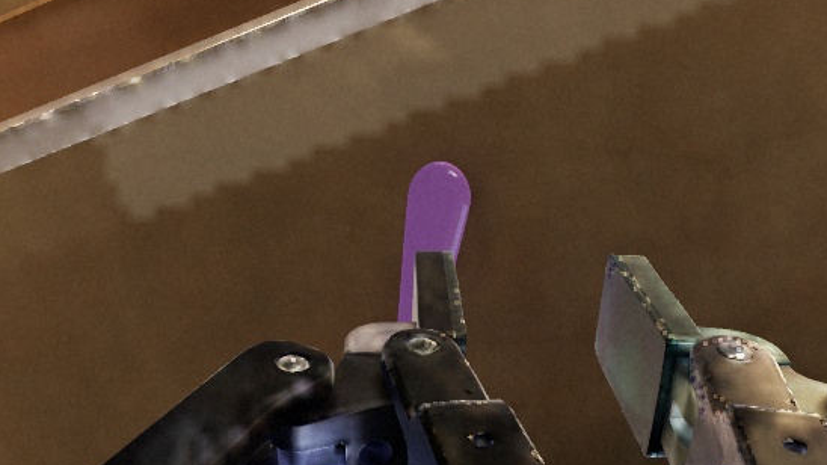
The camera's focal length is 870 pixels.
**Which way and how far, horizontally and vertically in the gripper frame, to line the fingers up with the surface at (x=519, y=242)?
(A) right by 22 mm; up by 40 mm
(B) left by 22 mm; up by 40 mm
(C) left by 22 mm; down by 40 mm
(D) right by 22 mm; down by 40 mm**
D

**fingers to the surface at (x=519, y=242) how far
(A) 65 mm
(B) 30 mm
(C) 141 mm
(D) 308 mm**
C

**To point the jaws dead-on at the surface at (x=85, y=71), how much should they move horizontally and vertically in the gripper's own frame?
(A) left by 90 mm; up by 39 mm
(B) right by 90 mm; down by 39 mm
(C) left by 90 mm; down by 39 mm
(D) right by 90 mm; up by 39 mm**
A

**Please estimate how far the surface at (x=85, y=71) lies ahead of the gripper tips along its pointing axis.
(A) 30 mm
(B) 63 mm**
A

